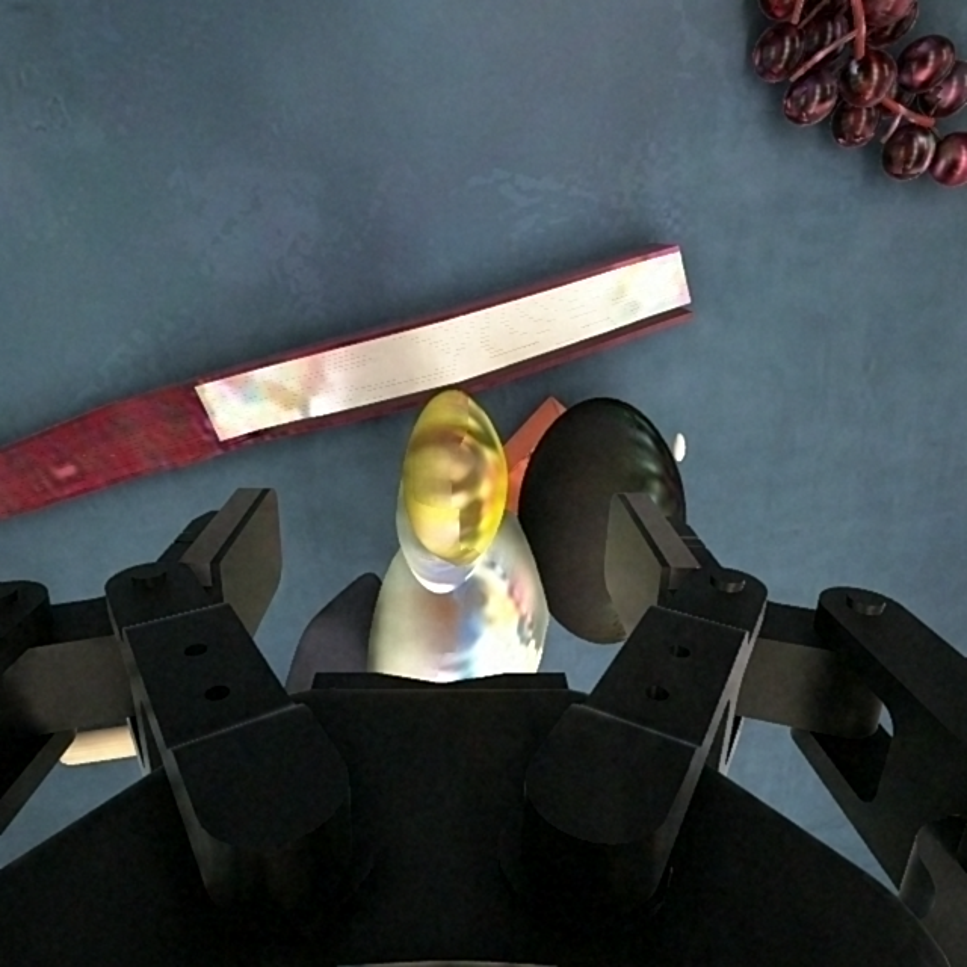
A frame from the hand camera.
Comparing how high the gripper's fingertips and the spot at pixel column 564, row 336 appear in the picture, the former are lower.
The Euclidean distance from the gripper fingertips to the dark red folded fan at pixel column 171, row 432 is 19 cm.
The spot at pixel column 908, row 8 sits 24 cm from the gripper's fingertips.
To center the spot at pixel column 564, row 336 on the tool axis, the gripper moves 4 cm to the right and 2 cm up.
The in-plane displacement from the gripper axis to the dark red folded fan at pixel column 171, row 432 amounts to 11 cm to the left and 2 cm down.
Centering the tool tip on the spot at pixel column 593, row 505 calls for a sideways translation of 4 cm to the right.
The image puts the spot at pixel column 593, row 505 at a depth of 20 cm.
